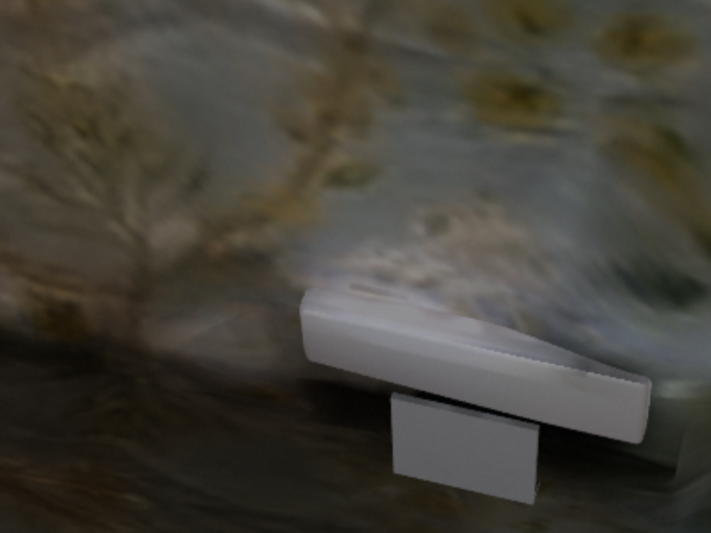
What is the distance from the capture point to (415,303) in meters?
0.82

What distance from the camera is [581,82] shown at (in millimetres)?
724

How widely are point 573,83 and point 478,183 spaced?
6.4 cm

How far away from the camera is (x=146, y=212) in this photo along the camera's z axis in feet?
2.73

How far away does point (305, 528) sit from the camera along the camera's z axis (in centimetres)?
98.0

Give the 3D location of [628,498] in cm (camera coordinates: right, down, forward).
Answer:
(11.2, 9.5, 86.9)

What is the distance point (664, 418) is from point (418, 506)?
0.523ft

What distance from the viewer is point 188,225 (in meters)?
0.83

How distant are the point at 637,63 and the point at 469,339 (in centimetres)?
14.7

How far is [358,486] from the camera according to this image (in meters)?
0.94

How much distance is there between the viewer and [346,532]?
97.5 centimetres

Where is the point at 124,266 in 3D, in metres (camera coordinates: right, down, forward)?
(-0.091, 0.000, 0.851)

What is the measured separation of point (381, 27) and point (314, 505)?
299 millimetres

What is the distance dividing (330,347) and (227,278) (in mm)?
49

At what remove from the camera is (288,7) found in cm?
74.4

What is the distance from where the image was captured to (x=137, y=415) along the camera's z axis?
922 mm

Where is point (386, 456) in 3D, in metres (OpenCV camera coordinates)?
(0.013, 0.080, 0.902)
